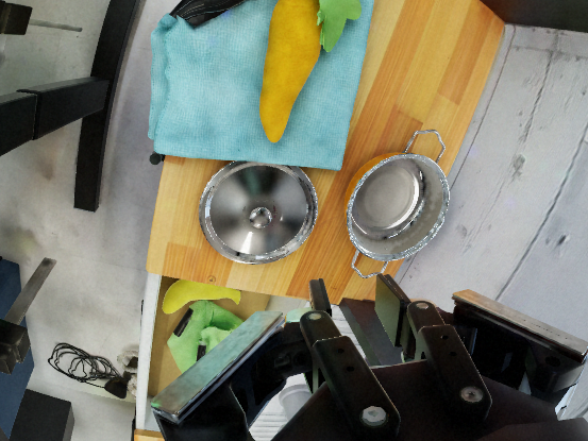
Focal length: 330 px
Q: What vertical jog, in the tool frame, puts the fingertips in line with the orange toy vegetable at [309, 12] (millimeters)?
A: up: 159
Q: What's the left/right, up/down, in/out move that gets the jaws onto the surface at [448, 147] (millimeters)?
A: right: 119, up: 81, forward: 132
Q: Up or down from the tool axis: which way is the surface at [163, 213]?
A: up
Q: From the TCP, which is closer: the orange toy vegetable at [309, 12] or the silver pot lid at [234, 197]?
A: silver pot lid
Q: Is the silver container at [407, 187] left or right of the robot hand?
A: right
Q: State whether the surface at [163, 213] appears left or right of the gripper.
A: left
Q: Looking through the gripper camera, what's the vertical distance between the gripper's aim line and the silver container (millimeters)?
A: up: 40
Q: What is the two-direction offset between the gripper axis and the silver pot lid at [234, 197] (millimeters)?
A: left: 73, up: 34
